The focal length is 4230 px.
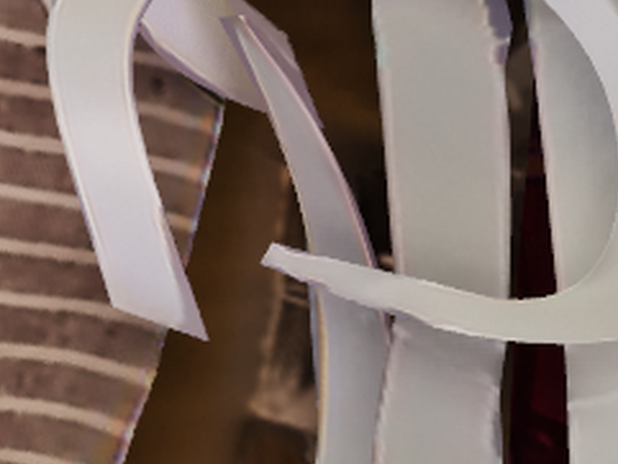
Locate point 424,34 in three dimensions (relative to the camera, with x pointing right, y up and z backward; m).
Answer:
(0.019, 0.033, -0.701)

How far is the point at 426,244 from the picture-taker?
2.240ft

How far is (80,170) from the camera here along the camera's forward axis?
2.230 feet

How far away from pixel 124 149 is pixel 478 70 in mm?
64

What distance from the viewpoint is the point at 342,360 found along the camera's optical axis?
2.250 ft

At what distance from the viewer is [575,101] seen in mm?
701

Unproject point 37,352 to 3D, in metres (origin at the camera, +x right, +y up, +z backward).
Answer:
(-0.045, -0.020, -0.692)

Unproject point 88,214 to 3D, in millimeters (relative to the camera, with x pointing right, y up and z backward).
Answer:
(-36, 3, -682)

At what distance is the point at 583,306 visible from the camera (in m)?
0.681

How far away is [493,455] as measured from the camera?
67.1cm

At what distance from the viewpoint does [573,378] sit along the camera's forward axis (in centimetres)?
68.0

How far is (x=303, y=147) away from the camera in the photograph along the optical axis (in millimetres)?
685

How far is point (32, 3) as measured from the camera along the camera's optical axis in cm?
72.4
